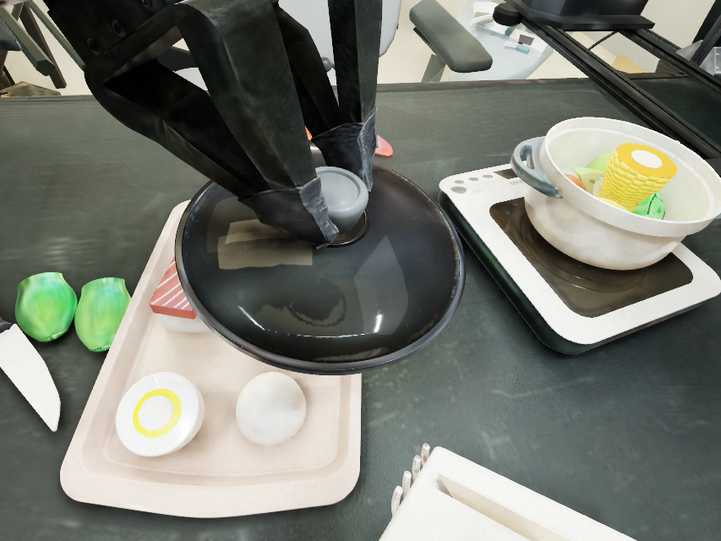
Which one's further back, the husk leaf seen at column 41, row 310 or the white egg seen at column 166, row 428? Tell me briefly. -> The husk leaf sits farther back.
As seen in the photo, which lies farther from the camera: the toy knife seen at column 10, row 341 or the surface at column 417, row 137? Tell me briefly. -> The surface at column 417, row 137 sits farther back.
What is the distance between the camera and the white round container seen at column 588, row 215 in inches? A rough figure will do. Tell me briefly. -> About 10 inches from the camera.
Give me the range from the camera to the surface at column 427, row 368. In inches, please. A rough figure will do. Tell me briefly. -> It's 10 inches away.
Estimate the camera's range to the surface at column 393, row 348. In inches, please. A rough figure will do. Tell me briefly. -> The depth is 5 inches.
